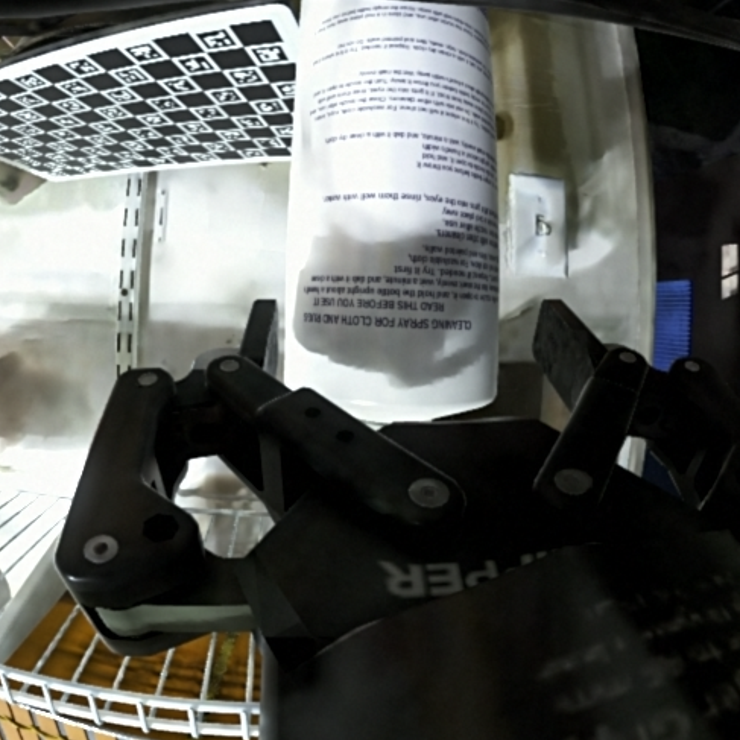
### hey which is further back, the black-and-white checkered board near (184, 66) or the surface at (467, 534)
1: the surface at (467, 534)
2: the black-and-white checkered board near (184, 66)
2

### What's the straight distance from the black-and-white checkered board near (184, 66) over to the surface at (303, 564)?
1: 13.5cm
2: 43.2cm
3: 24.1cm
3

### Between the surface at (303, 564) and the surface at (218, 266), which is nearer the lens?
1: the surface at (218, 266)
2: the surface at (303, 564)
2

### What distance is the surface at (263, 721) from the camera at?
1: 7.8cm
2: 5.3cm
2

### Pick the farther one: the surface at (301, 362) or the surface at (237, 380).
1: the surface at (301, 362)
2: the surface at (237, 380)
1

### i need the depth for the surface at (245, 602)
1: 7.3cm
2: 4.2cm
1

